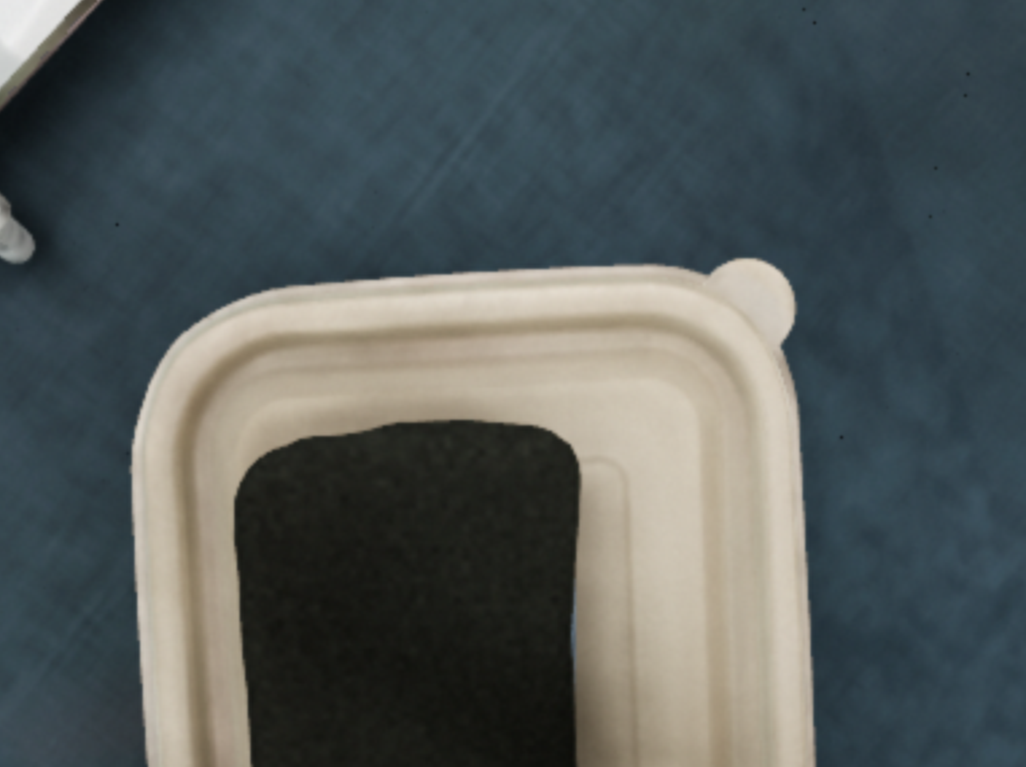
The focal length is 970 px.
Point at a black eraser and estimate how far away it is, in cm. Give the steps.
Pixel: (370, 542)
Edge pixels: (250, 753), (576, 753)
Apparent size = 576 - 250 = 326 px
Physical size: about 5.3 cm
Distance = focal length * physical size / apparent size = 970 * 5.3 / 326 = 15.8 cm
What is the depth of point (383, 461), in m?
0.15
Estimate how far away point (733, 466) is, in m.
0.18
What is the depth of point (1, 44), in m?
0.20
